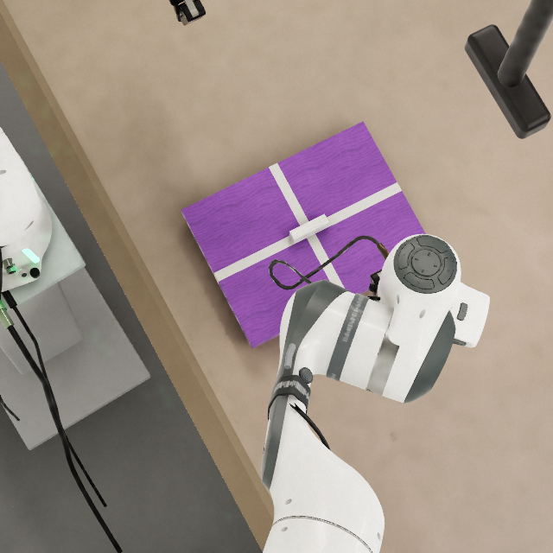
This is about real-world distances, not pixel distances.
need distance the point at (392,413) to the point at (391,216) -> 28cm
What's the straight distance from the point at (30,201) over to the point at (451,427)? -> 68cm
The point at (392,413) is how far from the camera? -> 212cm
